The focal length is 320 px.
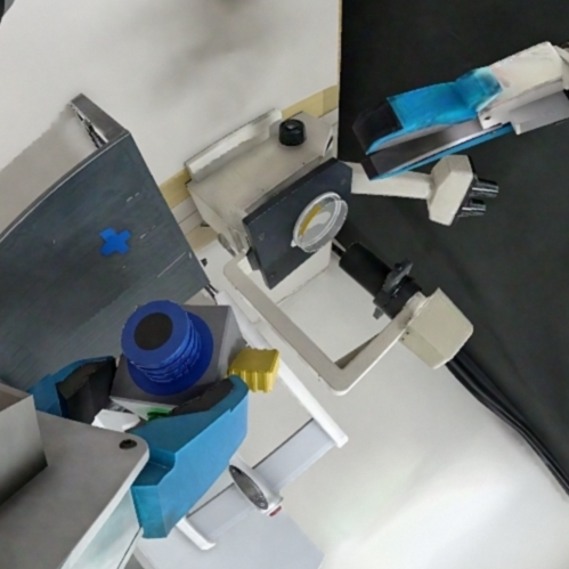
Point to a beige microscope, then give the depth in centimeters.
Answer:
[248, 209], 44.3 centimeters

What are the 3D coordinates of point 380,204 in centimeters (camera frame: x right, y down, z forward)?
(26.9, -22.7, 85.5)

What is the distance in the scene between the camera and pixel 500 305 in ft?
2.23

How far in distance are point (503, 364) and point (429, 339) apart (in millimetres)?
656

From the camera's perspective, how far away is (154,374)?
16.1 centimetres

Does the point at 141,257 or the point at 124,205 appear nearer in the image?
the point at 124,205

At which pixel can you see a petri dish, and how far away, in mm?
[320,232], 460 mm

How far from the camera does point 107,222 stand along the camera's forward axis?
0.25 m

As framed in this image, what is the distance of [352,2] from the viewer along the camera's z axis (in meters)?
0.47

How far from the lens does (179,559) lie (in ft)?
1.04

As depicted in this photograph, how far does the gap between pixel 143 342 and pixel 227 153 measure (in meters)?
0.39

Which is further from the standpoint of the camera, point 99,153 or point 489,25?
point 489,25

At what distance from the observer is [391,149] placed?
28.8 cm

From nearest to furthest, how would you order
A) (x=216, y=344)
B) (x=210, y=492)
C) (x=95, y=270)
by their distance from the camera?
(x=216, y=344), (x=95, y=270), (x=210, y=492)

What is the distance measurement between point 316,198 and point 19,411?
1.345 feet

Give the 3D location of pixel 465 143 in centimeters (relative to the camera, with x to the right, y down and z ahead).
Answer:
(17.2, -13.8, 25.1)

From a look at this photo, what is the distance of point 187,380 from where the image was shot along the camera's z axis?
16.9 cm

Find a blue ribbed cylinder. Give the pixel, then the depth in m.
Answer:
(152,332), 0.162 m

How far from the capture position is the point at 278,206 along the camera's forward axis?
38.1 cm

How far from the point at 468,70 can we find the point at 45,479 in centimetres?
68.1
